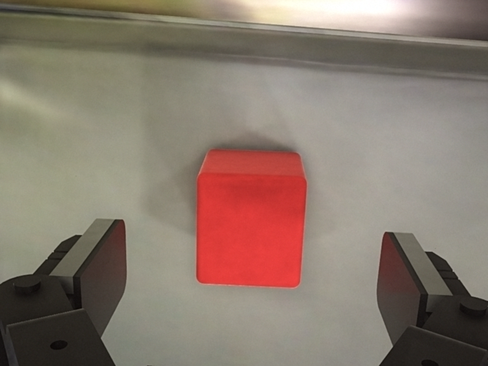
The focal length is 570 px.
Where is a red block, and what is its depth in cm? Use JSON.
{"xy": [243, 250], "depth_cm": 18.9}
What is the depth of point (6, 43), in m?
0.208
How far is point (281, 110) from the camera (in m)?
0.212
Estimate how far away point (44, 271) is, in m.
0.128
